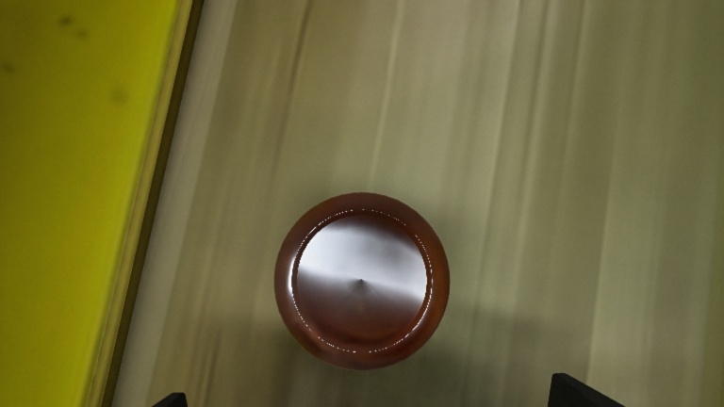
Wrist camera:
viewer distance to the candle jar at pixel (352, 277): 15.1 centimeters.
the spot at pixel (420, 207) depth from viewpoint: 21.8 centimeters.
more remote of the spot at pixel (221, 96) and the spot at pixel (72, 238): The spot at pixel (221, 96).
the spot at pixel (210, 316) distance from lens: 21.2 centimeters.
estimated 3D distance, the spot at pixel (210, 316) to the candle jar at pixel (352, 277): 9.8 centimeters.
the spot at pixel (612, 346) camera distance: 20.9 centimeters.
